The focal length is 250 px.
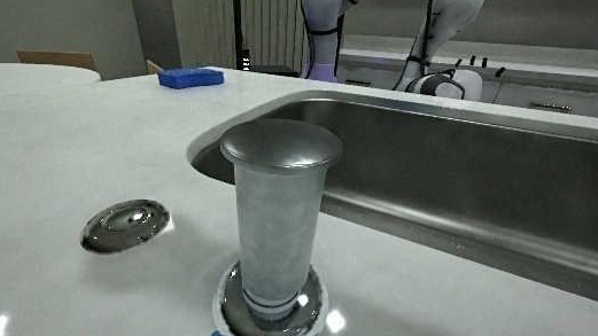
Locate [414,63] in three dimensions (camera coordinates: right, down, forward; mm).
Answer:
(321, -291, 692)

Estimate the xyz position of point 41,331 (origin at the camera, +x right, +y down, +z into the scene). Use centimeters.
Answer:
(-10.2, 6.5, 9.4)

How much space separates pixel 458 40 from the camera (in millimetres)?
1807

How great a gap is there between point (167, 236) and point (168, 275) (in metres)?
0.028

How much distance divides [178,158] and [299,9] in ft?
7.270

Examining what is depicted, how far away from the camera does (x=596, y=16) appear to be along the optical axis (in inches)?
59.94

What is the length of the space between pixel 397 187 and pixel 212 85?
0.461m

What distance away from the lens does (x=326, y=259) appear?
0.137 m

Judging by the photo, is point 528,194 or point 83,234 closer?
point 83,234

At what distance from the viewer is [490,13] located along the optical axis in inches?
66.27

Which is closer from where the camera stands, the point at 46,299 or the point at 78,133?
the point at 46,299

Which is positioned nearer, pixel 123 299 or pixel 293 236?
pixel 293 236

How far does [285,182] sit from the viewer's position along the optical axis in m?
0.067

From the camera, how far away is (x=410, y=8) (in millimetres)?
1829

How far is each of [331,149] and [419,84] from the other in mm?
641

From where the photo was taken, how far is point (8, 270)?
4.54 inches

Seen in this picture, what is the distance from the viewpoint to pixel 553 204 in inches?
18.30
